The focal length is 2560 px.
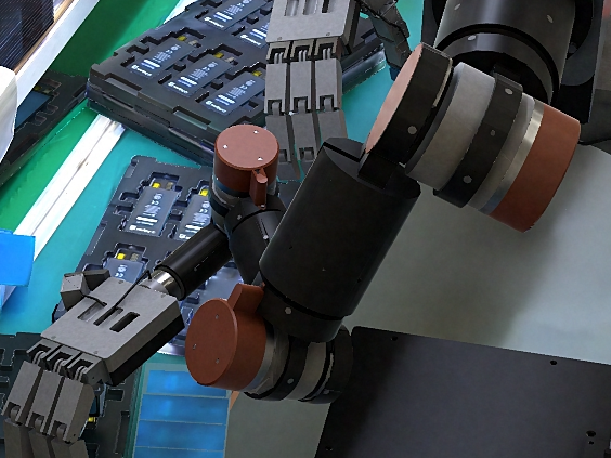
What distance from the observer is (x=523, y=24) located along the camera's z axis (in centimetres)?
252.7

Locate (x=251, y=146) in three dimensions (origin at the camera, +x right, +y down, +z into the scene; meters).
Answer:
(-0.057, -0.087, 2.712)

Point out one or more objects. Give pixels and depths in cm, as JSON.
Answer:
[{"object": "black battery tray", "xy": [252, 114], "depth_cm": 321.5}, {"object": "blue film", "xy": [161, 406], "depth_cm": 284.7}]

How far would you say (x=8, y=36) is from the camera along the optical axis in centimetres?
292.8

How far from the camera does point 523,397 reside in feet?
11.319

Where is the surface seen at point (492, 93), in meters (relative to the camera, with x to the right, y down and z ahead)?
(0.177, -0.128, 2.427)

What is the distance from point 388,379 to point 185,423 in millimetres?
690

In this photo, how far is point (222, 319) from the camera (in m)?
2.517

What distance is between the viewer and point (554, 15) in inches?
101.37

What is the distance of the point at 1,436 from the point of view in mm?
2770

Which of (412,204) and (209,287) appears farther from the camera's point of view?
(209,287)

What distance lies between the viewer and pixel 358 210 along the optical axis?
96.53 inches

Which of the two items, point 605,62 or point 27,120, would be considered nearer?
point 605,62

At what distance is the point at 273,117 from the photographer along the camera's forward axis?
3082 mm

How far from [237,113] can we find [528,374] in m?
0.585

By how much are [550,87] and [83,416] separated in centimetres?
57.8

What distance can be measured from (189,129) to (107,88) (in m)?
0.136

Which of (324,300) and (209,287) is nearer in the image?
(324,300)
